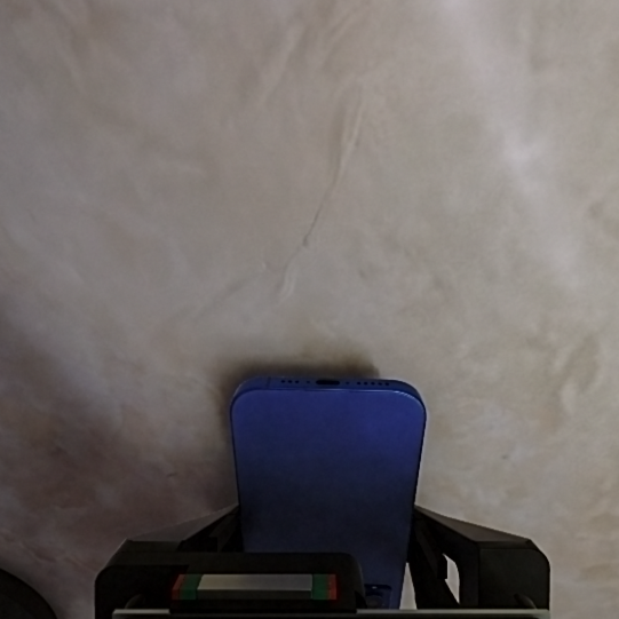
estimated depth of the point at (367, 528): 16.5cm.
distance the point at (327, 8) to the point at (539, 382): 16.3cm.
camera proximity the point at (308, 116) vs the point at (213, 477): The point at (308, 116).
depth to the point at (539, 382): 16.8cm.
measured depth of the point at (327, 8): 11.9cm.
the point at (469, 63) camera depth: 12.3cm.
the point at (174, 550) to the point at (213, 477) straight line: 8.4cm.
